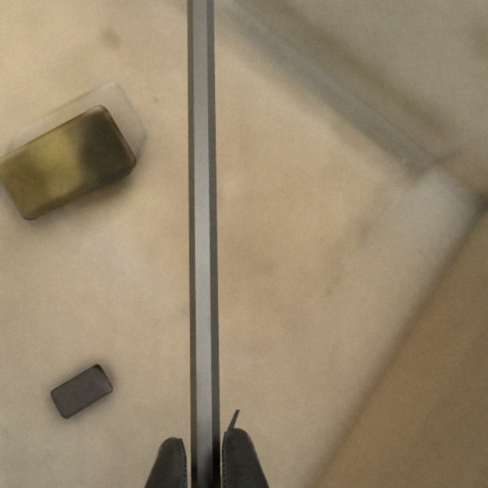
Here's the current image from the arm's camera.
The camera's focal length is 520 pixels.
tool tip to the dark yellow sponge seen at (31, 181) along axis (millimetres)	226
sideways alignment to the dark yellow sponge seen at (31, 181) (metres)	left: 0.108
